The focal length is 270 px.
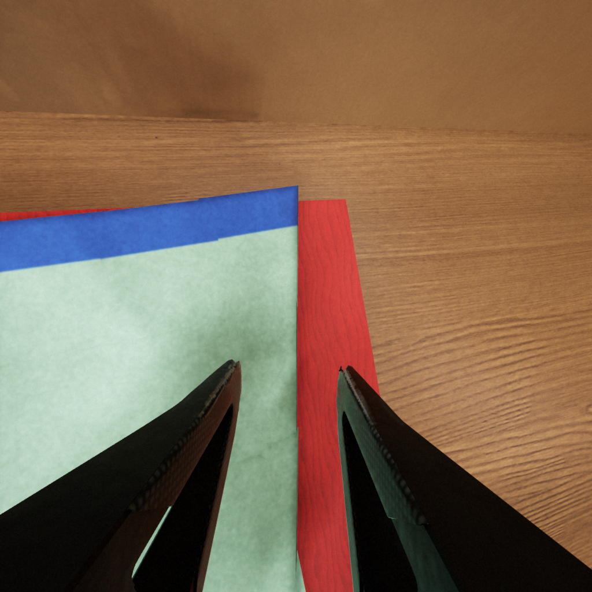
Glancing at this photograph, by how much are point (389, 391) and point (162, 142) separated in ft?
1.087

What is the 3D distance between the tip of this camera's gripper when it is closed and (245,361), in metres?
0.067

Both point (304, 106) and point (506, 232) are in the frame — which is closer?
point (304, 106)

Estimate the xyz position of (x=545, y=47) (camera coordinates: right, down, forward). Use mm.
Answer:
(225, -225, 244)

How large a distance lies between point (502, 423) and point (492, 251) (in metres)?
0.198

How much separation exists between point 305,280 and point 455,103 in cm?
28.9

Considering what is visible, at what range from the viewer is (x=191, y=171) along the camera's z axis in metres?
0.261

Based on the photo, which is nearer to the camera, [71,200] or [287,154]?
[71,200]

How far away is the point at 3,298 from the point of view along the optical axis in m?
0.138

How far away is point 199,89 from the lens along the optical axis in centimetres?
23.8

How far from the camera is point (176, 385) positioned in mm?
150

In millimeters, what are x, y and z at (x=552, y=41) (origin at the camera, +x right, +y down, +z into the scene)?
(228, -226, 240)

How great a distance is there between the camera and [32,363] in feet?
0.448

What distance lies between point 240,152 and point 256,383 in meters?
0.231

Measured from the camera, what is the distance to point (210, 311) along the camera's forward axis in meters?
0.159

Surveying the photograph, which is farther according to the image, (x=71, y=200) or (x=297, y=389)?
(x=71, y=200)

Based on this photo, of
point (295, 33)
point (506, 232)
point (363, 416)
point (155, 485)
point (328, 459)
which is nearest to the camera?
point (155, 485)

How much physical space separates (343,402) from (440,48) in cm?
30.5

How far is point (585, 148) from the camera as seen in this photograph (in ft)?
1.281

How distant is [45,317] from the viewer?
0.141 meters

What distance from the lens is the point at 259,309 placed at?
0.165 meters

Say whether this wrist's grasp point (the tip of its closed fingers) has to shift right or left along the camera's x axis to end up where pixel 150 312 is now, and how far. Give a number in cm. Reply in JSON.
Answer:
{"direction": "left", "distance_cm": 7.9}

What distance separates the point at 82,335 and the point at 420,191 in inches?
13.51

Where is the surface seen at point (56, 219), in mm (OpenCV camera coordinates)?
(-131, -41, 148)

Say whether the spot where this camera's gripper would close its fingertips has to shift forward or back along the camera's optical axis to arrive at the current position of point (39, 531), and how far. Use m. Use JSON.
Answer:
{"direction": "back", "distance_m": 0.065}

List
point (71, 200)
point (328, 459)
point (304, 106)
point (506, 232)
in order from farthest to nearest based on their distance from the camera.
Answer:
point (506, 232), point (304, 106), point (71, 200), point (328, 459)

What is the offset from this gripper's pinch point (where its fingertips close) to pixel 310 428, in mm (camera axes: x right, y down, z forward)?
(12, 53, 68)
